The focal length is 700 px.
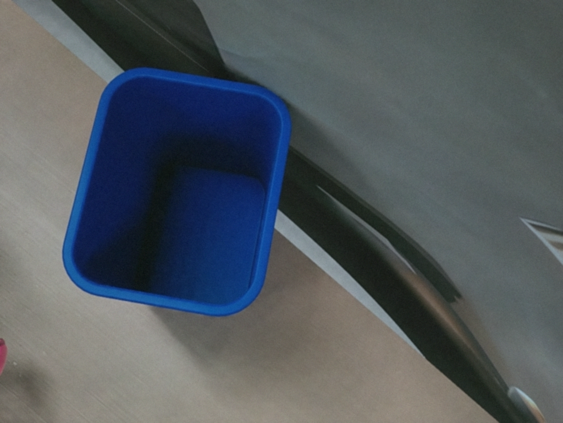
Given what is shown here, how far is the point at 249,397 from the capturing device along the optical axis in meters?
0.884

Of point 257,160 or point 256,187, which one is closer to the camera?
point 257,160

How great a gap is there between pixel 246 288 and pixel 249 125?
0.755ft

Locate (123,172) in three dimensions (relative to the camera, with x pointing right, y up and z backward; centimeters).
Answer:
(-18.0, 4.5, -80.1)

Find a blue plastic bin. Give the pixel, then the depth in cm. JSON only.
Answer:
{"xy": [158, 167], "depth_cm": 93.4}

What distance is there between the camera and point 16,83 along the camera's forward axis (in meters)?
0.983

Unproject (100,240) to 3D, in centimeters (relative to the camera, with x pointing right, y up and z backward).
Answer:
(-19.5, -3.2, -75.6)

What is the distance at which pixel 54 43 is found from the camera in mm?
999

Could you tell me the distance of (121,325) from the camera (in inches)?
35.55

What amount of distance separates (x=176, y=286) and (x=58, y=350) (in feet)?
0.557

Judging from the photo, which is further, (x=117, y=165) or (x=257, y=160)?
(x=257, y=160)

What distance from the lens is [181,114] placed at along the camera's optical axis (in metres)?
0.802

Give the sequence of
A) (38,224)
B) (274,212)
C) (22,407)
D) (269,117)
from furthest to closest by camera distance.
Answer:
(38,224)
(22,407)
(269,117)
(274,212)

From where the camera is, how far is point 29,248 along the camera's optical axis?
925 mm

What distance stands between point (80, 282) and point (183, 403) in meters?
0.279

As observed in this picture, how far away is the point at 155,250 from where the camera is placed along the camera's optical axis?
3.031 ft

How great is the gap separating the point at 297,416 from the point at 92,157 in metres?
0.414

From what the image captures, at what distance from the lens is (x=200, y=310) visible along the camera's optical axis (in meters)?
0.668
